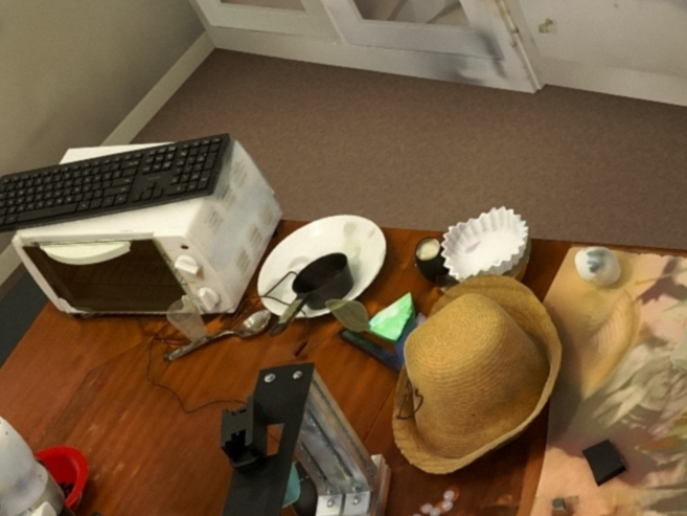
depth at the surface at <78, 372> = 8.8 feet
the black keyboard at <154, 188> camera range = 8.4 feet
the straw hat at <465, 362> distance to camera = 7.1 feet
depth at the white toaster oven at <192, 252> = 8.2 feet
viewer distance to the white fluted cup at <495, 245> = 8.0 feet
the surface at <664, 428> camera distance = 6.9 feet
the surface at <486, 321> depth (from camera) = 7.2 feet
